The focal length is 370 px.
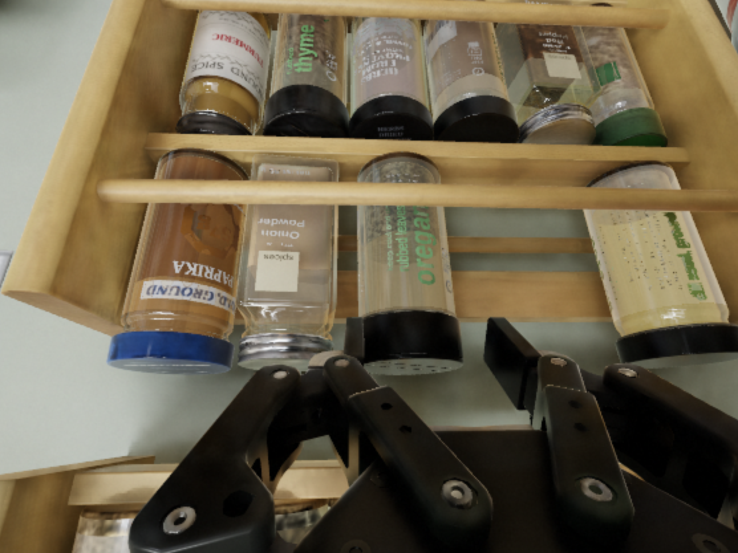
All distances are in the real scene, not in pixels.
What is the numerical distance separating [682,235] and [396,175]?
14.4 cm

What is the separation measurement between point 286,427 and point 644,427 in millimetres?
111

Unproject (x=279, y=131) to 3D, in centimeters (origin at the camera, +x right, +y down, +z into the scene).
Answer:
(-5.1, -8.3, 21.2)

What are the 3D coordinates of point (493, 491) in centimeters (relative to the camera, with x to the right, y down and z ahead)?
(2.5, 4.3, 7.5)

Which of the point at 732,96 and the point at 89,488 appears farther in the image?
the point at 732,96

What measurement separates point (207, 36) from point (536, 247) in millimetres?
237

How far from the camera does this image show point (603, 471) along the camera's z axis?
0.071 m

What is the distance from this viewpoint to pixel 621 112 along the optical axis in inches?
8.56

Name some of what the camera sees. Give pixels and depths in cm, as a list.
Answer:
- spice jar (653, 280): 18.1 cm
- onion powder jar (305, 299): 16.6 cm
- wooden spice shelf (725, 138): 18.8 cm

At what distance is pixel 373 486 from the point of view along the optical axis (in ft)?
0.247

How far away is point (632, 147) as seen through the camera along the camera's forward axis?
0.208 m

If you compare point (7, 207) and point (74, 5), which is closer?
point (7, 207)

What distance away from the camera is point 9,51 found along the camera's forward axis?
292 mm

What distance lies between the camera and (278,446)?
0.113 m

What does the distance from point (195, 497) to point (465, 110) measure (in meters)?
0.209

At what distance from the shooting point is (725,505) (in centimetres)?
8.3

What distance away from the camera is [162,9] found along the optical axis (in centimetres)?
20.5

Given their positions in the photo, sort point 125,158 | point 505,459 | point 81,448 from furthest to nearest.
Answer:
point 81,448, point 125,158, point 505,459
